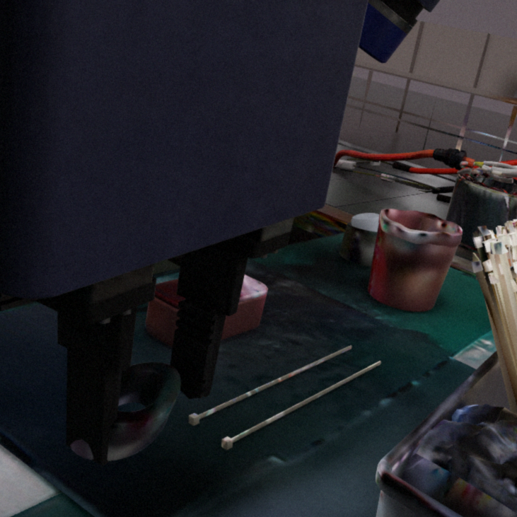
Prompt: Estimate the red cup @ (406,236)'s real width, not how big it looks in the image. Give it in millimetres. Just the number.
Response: 67

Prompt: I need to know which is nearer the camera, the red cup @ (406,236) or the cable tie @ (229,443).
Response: cable tie

